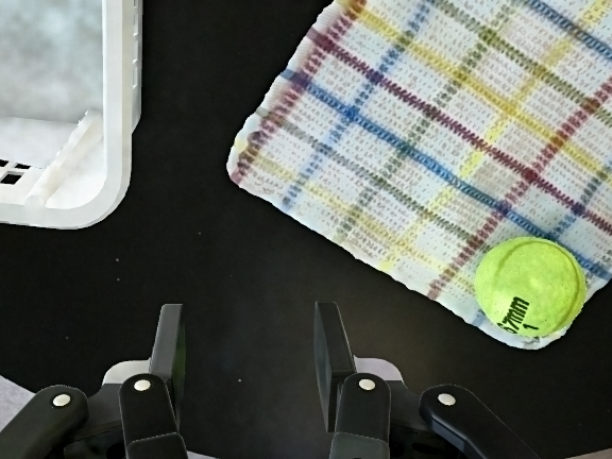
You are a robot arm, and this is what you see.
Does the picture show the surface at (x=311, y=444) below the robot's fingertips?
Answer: yes
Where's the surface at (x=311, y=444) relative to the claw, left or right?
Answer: right
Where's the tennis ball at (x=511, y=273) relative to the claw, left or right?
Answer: right
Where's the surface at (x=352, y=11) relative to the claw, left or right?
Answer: right
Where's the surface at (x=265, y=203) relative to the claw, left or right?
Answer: right
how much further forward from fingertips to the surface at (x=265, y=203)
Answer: 21.9 cm
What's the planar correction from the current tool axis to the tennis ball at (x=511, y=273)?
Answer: right 17.0 cm and down 6.9 cm
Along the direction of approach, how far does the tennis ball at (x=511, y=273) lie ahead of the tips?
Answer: 15.7 cm
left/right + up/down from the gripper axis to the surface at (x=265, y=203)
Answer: right 1.6 cm and down 4.7 cm
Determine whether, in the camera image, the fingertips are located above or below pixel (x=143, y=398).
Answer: above
